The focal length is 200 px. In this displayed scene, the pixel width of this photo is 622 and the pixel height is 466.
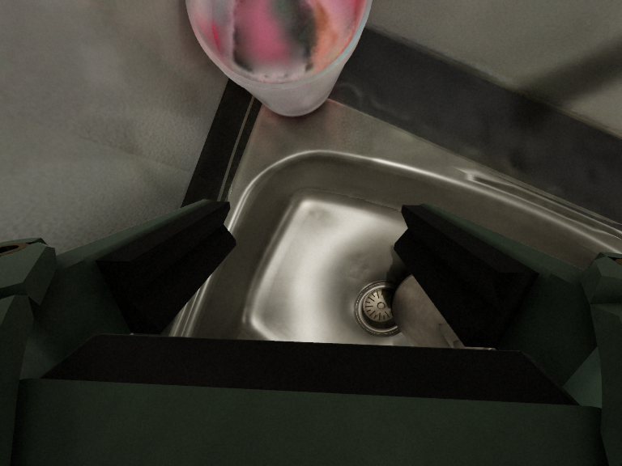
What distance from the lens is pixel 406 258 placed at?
0.08 metres

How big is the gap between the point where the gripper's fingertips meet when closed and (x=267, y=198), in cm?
17.6

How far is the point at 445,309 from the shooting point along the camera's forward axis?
0.05 m

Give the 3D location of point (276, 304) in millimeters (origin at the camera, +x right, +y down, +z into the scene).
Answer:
(-71, 149, 407)

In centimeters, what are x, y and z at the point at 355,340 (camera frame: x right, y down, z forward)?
(9.6, 22.9, 41.9)

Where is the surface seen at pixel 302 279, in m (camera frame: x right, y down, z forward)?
(-0.017, 0.096, 0.403)

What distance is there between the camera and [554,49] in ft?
0.47

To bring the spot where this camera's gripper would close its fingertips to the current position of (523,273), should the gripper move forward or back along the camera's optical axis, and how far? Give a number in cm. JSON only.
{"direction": "back", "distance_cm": 6.3}

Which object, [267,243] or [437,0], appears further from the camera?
[267,243]

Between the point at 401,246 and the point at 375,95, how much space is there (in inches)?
6.87

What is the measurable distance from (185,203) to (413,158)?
0.24m

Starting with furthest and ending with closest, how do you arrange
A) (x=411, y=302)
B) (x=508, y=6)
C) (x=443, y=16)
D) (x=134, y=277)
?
1. (x=411, y=302)
2. (x=443, y=16)
3. (x=508, y=6)
4. (x=134, y=277)

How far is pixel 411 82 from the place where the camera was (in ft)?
0.61

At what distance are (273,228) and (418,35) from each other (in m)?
0.31

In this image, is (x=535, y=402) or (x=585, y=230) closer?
(x=535, y=402)

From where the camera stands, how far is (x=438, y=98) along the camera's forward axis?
0.19m

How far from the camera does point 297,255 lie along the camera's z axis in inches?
15.60

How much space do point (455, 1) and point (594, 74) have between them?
12.0 centimetres

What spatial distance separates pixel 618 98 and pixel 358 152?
0.20m

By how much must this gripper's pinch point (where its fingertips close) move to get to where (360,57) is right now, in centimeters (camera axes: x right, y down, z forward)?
(4.5, -15.9, 8.6)

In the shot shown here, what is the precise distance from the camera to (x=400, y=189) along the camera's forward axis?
0.832 feet

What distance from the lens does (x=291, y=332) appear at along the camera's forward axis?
413 millimetres

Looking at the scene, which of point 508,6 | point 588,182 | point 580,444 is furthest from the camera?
point 588,182

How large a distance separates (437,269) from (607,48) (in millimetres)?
220

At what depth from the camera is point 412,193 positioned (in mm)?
255

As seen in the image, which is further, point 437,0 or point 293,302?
point 293,302

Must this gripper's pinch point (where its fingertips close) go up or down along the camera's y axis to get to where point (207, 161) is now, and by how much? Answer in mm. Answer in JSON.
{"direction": "up", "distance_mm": 66}
